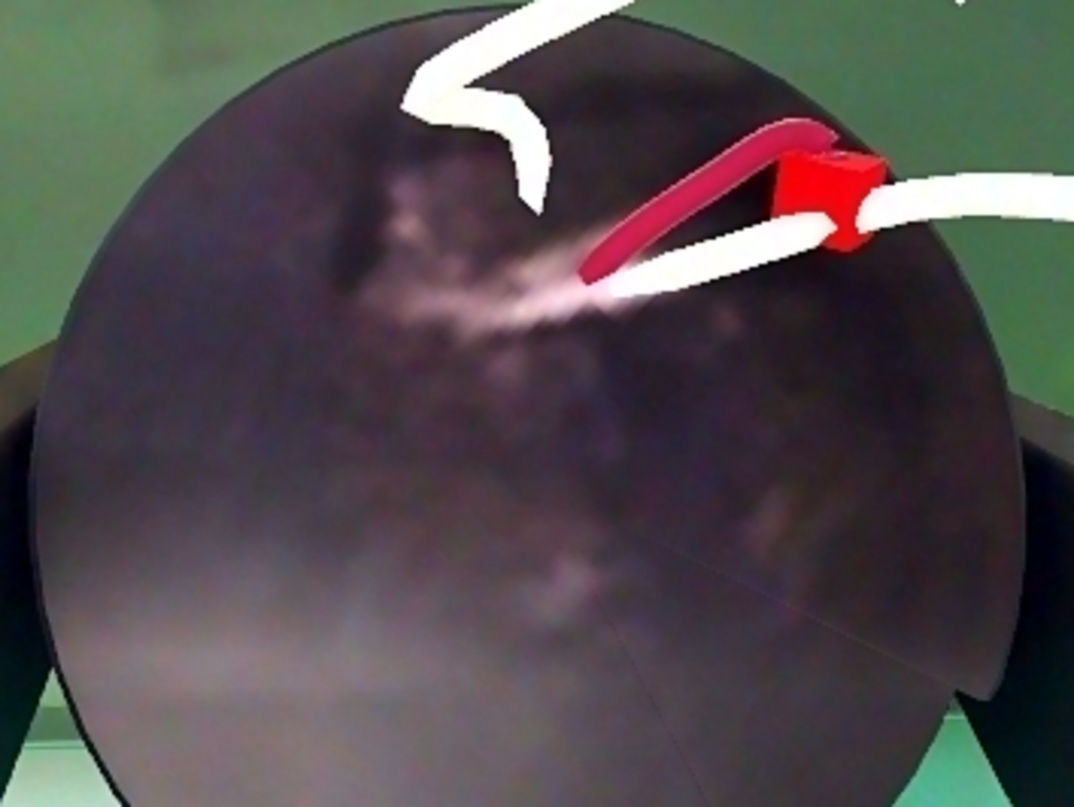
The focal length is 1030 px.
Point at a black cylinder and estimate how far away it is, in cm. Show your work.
Location: (577, 617)
Edges: (419, 15), (1013, 634)
Apparent size = sqrt((1013 - 419)^2 + (634 - 15)^2) = 858 px
Real size: about 6.5 cm
Distance = focal length * real size / apparent size = 1030 * 6.5 / 858 = 7.8 cm
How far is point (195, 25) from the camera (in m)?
0.335
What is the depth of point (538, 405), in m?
0.077
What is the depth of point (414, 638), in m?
0.075
